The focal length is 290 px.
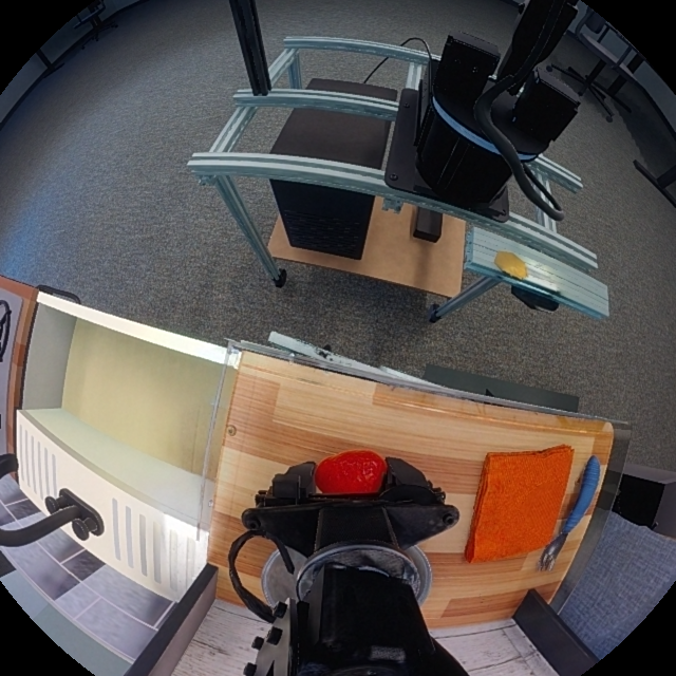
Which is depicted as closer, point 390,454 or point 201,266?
point 390,454

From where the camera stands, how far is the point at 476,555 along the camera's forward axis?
174 mm

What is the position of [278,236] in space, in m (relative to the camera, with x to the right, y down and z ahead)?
(-0.132, -0.226, 0.599)

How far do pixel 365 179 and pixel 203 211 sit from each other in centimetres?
76.6

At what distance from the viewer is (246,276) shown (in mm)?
762

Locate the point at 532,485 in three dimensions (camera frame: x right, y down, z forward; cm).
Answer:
(16.8, 12.7, 18.4)

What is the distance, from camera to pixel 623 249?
0.812m

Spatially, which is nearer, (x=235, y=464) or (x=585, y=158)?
(x=235, y=464)

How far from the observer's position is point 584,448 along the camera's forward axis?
19.7cm

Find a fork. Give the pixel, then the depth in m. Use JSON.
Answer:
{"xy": [579, 508], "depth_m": 0.173}

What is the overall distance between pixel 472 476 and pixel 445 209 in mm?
246

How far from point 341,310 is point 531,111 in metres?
0.649

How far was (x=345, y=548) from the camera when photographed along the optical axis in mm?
65

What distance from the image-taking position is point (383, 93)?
1.174ft

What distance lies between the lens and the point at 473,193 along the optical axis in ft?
0.655

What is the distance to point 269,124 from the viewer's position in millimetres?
854

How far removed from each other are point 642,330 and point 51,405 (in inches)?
72.95

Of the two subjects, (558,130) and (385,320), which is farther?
(385,320)

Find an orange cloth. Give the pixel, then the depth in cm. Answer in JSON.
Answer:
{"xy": [507, 498], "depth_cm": 18.4}
